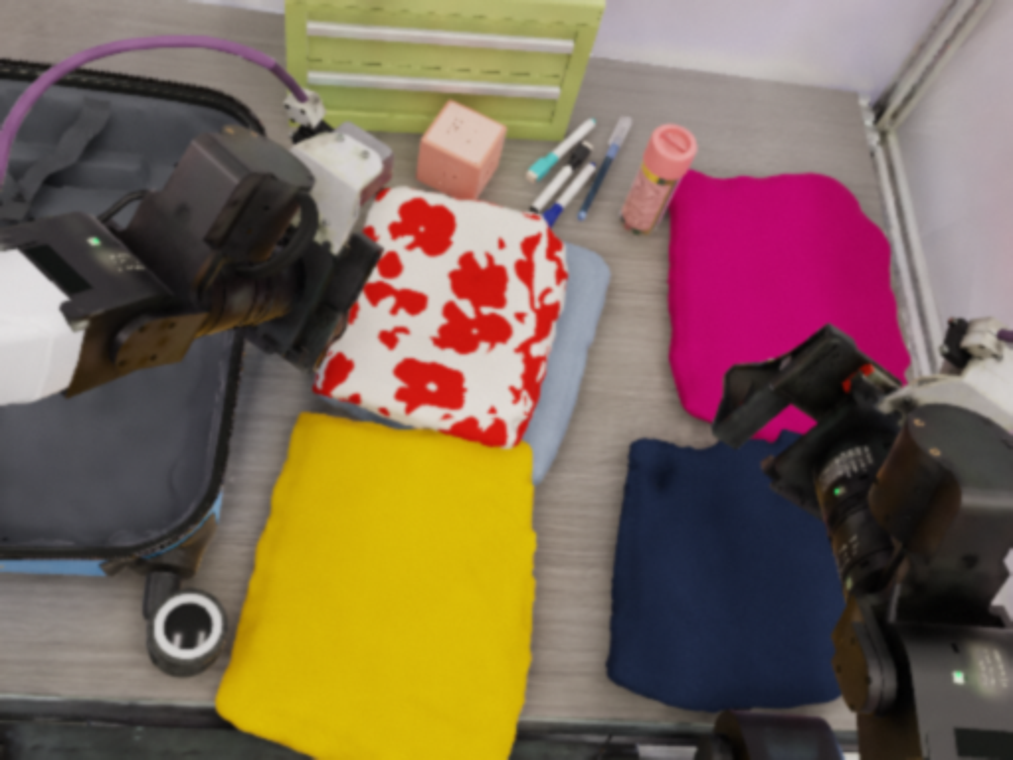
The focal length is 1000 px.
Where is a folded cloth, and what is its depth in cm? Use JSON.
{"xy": [432, 646], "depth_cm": 75.5}
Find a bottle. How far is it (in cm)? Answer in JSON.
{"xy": [649, 206], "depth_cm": 95.9}
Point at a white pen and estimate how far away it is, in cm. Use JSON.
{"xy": [574, 159], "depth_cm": 102.3}
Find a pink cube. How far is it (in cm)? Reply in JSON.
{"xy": [465, 157], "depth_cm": 93.9}
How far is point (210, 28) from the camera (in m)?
1.039
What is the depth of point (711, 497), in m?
0.855
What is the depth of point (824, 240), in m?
1.002
